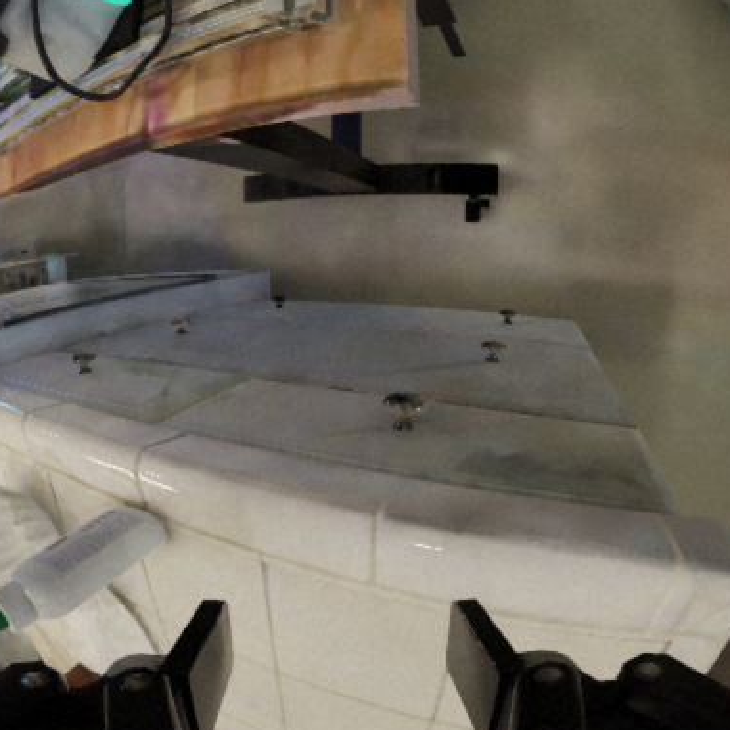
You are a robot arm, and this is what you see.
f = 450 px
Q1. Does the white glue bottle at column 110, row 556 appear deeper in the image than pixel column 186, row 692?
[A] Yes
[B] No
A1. A

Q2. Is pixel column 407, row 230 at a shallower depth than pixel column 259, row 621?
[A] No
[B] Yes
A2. A

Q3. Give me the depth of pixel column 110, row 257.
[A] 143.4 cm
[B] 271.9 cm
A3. A

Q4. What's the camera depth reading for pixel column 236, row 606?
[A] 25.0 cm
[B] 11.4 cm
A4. A

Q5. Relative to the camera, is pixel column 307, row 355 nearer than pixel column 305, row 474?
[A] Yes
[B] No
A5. B

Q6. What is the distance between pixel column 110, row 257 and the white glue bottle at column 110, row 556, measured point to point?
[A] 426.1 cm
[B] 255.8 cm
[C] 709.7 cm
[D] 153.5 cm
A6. D

